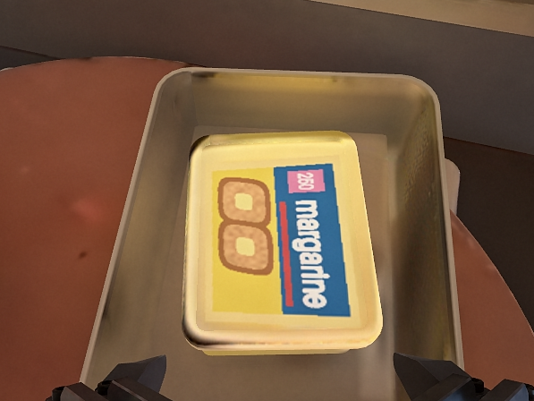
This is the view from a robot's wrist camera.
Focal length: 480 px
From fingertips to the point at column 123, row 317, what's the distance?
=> 10.1 centimetres
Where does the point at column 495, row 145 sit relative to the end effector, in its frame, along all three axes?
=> right: 18.5 centimetres / up: 11.5 centimetres / forward: 17.4 centimetres
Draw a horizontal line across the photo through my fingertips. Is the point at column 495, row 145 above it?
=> yes
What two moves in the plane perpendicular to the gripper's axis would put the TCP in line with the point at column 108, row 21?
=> left: 13.3 centimetres / up: 22.0 centimetres
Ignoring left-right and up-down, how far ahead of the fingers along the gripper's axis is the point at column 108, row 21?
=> 16.5 centimetres
